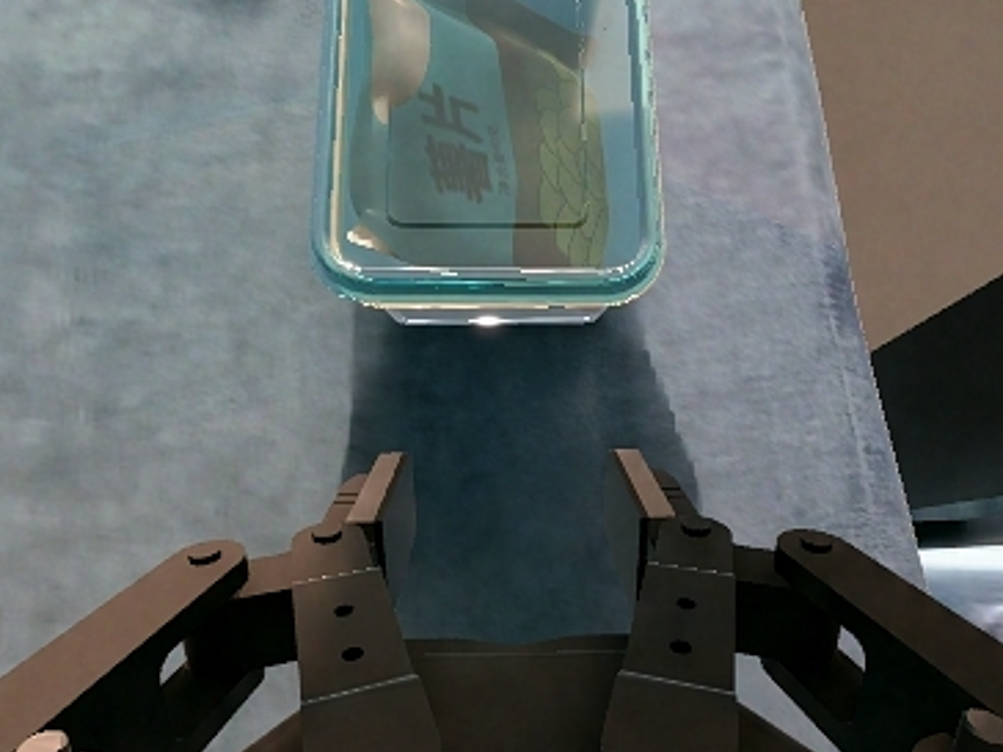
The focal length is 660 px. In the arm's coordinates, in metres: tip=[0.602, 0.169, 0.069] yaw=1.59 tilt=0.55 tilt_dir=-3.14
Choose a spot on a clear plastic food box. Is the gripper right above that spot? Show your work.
Clear plastic food box: pixel (428, 318)
Spot straight below the gripper: (506, 523)
Gap right in the picture ≈ -0.028 m
Gap up in the picture ≈ 0.075 m
Picture right, in the arm's axes = (cos(yaw), sin(yaw)) = (cos(1.59), sin(1.59)) = (-0.019, 1.000)
Picture up, in the arm's axes = (-sin(yaw), cos(yaw)) = (-1.000, -0.019)
Move = gap right × picture right + gap up × picture up = -0.028 × (-0.019, 1.000) + 0.075 × (-1.000, -0.019) = (-0.074, -0.029) m
Goal = tip + move = (0.602, 0.169) + (-0.074, -0.029) = (0.528, 0.140) m
Distance to move = √((-0.074)² + (-0.029)²) = 0.079 m
Lined up (within 0.02 m)? 0.079 ≥ 0.02, so no
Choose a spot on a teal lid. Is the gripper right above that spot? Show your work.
Teal lid: pixel (505, 155)
Spot straight below the gripper: (506, 523)
Gap right in the picture ≈ 0.001 m
Gap up in the picture ≈ 0.113 m
Picture right, in the arm's axes = (cos(yaw), sin(yaw)) = (cos(1.59), sin(1.59)) = (-0.019, 1.000)
Picture up, in the arm's axes = (-sin(yaw), cos(yaw)) = (-1.000, -0.019)
Move = gap right × picture right + gap up × picture up = 0.001 × (-0.019, 1.000) + 0.113 × (-1.000, -0.019) = (-0.113, -0.001) m
Goal = tip + move = (0.602, 0.169) + (-0.113, -0.001) = (0.489, 0.168) m
Distance to move = √((-0.113)² + (-0.001)²) = 0.113 m
Lined up (within 0.02 m)? 0.113 ≥ 0.02, so no
